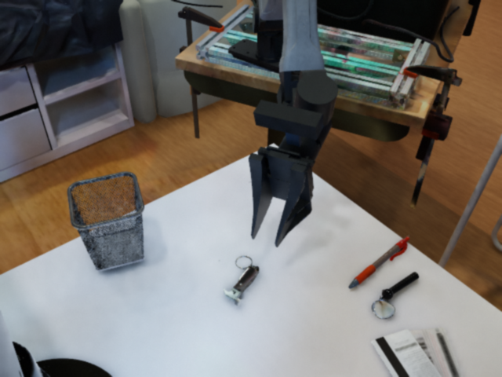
Not the length, the width: how wide is the gray pen holder at (125, 255)? Reply in plain English.
The span of the gray pen holder at (125, 255) from edge to edge is 89 millimetres.

Length of the gray pen holder at (125, 255)? Reply in plain English.
The longest measurement of the gray pen holder at (125, 255) is around 137 millimetres.

depth from camera for the gray pen holder at (125, 255)
Reply in plain English.
Seen from the camera, the gray pen holder at (125, 255) lies at a depth of 806 millimetres.

